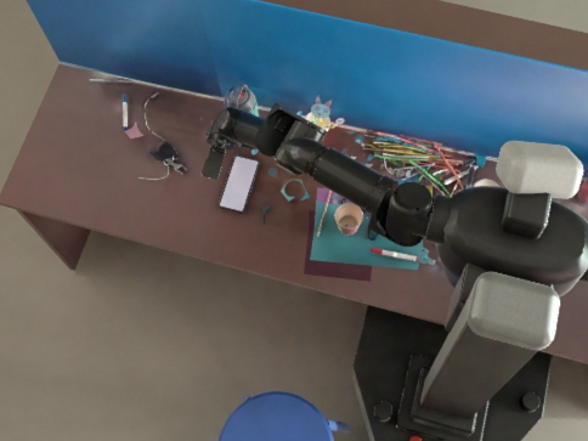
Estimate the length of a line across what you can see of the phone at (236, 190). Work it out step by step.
Actual size ≈ 16.3 cm
Edges: (230, 211), (248, 157)
Size in the image = sqrt((248 - 230)^2 + (211 - 157)^2) = 57 px
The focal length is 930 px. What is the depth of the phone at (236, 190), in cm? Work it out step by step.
Depth = focal length * actual size / size in the image = 930 * 16.3 / 57 = 265.9 cm
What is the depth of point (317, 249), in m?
2.514
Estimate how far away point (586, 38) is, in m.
2.792
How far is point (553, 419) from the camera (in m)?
3.005
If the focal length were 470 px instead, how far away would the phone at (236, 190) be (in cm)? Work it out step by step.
Depth = focal length * actual size / size in the image = 470 * 16.3 / 57 = 134.4 cm
